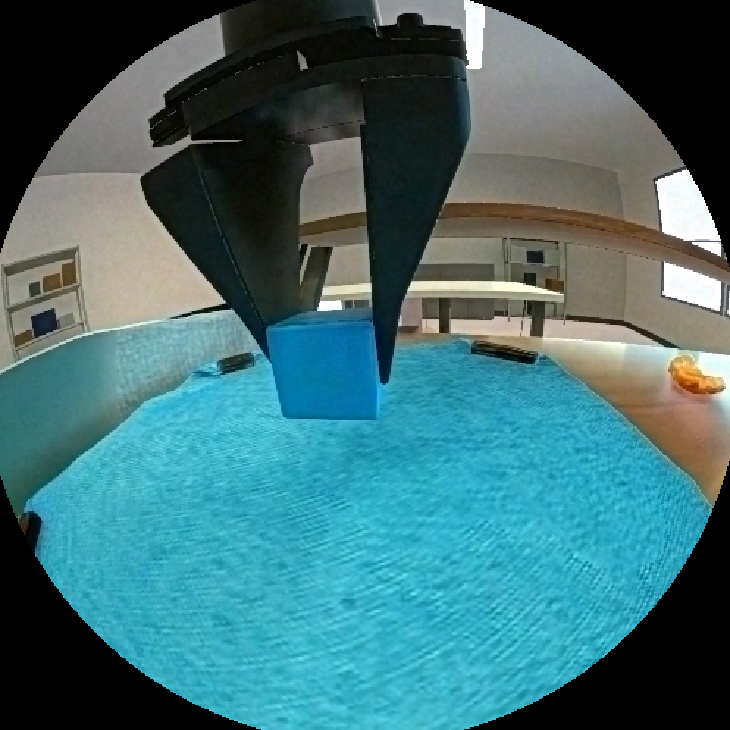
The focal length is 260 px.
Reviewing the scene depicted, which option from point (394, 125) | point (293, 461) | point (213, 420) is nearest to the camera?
point (394, 125)

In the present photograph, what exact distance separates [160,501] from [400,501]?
0.285 feet

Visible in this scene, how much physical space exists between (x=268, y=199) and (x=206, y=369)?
17.3cm

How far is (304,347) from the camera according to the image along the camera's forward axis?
0.07 metres

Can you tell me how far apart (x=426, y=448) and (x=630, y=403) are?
0.13m

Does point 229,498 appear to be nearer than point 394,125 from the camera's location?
No

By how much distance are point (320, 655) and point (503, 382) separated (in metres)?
0.15

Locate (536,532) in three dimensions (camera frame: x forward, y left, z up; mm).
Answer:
(50, -47, -46)

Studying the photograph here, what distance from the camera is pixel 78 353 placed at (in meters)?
0.13

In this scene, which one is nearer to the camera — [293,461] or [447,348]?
[293,461]

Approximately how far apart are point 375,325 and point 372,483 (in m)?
0.05

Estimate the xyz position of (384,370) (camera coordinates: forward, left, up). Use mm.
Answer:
(76, -6, -2)

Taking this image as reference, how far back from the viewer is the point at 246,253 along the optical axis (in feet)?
0.19

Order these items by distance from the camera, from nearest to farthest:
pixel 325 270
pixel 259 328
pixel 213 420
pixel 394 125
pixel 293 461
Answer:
pixel 394 125, pixel 259 328, pixel 293 461, pixel 213 420, pixel 325 270

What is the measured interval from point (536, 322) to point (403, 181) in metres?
1.00

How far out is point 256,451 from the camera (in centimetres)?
9.9

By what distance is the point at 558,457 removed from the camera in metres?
0.07

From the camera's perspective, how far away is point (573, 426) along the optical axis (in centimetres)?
8.9

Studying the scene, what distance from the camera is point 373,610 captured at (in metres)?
0.04

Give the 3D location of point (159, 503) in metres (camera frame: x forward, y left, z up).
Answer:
(0.066, 0.076, -0.051)

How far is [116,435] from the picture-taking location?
105 mm

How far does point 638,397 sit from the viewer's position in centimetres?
9.8

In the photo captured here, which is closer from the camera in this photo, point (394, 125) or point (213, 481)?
point (394, 125)
